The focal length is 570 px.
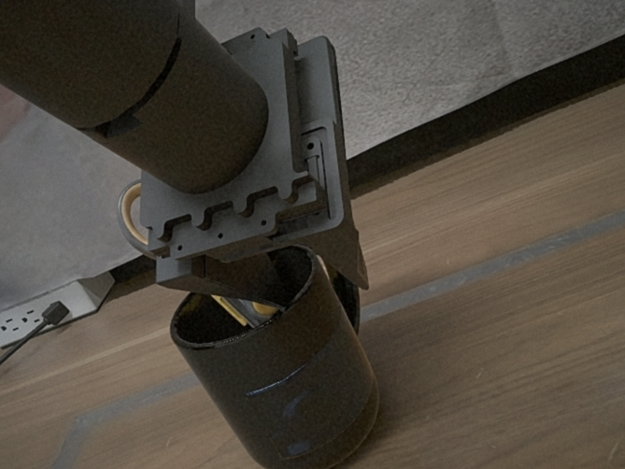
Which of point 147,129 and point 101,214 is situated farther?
point 101,214

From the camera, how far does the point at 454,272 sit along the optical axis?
1.451 ft

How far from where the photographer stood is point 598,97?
2.009 feet

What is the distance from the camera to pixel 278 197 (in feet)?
0.717

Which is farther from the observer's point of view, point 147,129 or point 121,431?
point 121,431

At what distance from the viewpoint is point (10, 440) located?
1.649 feet

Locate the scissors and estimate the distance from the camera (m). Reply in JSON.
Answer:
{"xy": [130, 227], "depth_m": 0.323}

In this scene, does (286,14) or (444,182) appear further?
(444,182)

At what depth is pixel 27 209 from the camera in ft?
2.025

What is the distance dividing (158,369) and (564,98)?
54.4cm

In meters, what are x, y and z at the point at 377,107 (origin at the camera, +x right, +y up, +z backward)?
(0.068, 0.132, -0.588)

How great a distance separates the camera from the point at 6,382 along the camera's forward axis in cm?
61.1

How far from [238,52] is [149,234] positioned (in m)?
0.087

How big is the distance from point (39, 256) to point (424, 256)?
431 mm

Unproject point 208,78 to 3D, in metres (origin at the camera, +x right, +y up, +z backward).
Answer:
(-0.035, 0.053, -0.194)

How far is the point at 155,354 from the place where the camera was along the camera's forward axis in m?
0.528

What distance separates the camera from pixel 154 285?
674mm

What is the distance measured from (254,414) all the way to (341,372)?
5.1 cm
